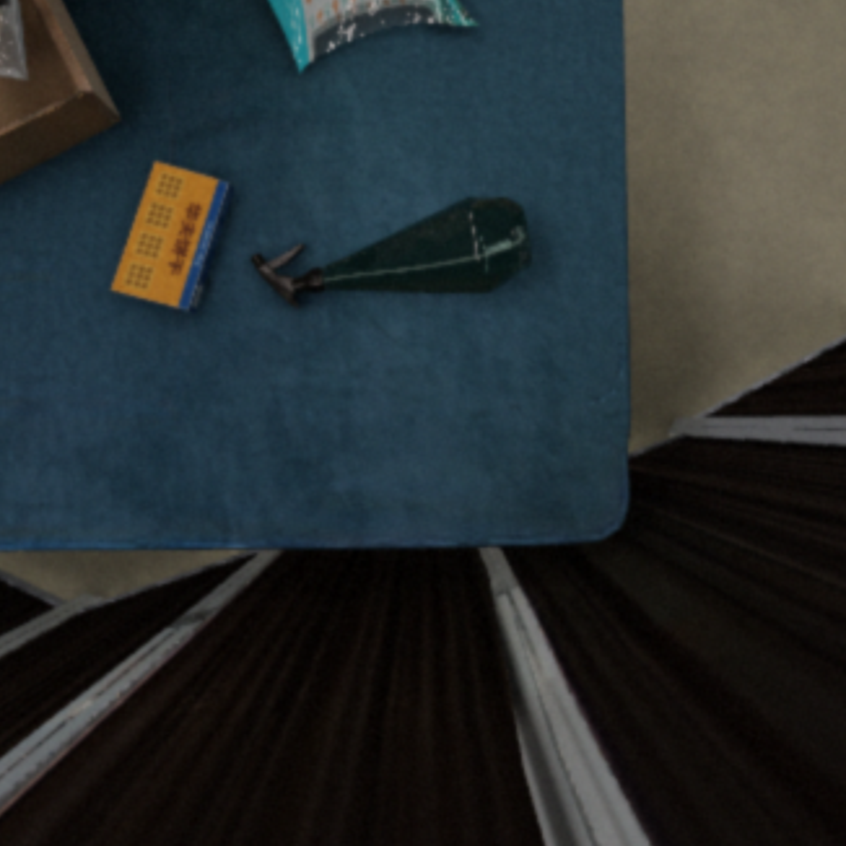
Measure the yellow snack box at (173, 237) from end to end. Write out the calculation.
Real span ≈ 16.0 cm
Edge pixels: (153, 301), (194, 171)
Span in pixels = sqrt((194 - 153)^2 + (301 - 171)^2) = 136 px
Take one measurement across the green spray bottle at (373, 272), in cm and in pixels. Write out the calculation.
Real span ≈ 28.9 cm
Edge pixels: (282, 297), (529, 231)
Span in pixels = sqrt((529 - 282)^2 + (297 - 231)^2) = 256 px
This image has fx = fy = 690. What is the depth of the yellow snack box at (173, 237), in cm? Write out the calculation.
Distance = focal length * real span / span in pixels = 690 * 16.0 / 136 = 81.2 cm
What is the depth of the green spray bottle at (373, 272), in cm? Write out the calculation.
Distance = focal length * real span / span in pixels = 690 * 28.9 / 256 = 77.9 cm
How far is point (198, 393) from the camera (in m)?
0.819
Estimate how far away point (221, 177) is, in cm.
83.3
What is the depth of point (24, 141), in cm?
77.1
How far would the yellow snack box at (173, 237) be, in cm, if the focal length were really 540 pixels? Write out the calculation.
Distance = focal length * real span / span in pixels = 540 * 16.0 / 136 = 63.5 cm
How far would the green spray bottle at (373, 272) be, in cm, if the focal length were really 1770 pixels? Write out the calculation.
Distance = focal length * real span / span in pixels = 1770 * 28.9 / 256 = 199.8 cm
